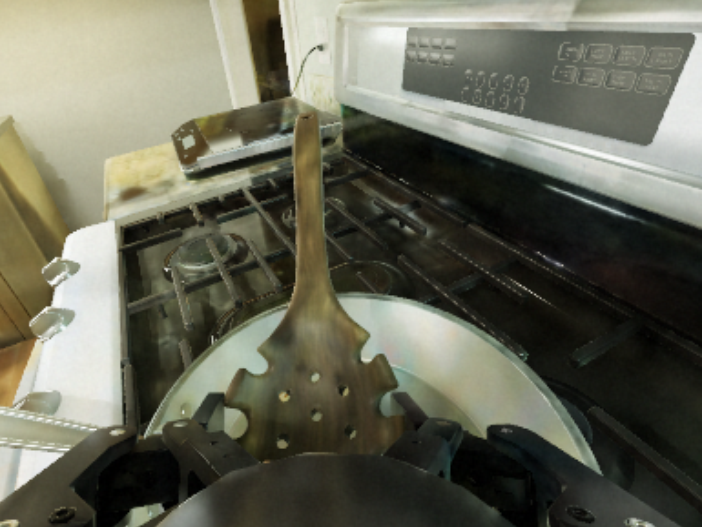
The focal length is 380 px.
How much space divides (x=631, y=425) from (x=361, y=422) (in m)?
0.298

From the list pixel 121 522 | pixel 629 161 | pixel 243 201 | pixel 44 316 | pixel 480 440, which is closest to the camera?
pixel 121 522

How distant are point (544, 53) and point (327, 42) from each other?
0.773 meters

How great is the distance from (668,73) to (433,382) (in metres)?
0.293

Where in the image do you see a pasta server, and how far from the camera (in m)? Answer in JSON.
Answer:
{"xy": [323, 320], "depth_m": 0.185}

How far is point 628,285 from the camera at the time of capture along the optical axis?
1.380ft

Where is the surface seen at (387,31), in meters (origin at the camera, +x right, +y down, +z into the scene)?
(0.044, -0.346, 0.549)

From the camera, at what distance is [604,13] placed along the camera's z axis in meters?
0.330

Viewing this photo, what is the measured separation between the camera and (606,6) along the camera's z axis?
32.8 centimetres

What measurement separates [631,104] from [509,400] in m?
0.256

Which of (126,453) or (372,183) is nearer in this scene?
(126,453)

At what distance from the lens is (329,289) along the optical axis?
0.643 ft

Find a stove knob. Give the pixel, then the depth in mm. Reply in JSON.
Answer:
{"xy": [39, 325], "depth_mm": 407}

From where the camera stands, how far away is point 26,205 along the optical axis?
4.843ft

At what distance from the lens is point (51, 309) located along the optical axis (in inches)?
16.19

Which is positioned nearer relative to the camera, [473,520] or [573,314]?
[473,520]

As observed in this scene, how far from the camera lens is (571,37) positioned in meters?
0.358

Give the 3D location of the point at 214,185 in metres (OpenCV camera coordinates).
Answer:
(-0.293, -0.168, 0.742)

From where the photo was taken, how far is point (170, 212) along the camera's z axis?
639mm
